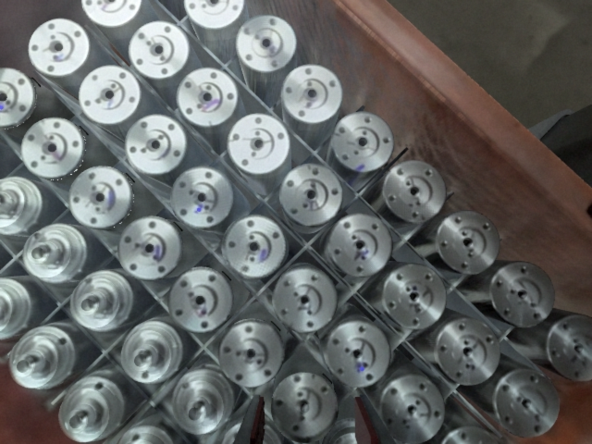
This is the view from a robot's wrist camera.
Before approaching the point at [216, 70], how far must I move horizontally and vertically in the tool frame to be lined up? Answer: 5.7 cm to the left, 20.1 cm up
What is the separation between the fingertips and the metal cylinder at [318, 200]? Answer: ~12.1 cm
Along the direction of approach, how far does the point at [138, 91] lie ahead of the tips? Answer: ~1.2 cm
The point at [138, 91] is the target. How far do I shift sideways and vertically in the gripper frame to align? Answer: 10.5 cm to the left, 18.8 cm up
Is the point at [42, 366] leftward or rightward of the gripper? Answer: left
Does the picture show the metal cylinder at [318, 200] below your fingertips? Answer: no
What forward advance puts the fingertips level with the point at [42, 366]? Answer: ~1.8 cm
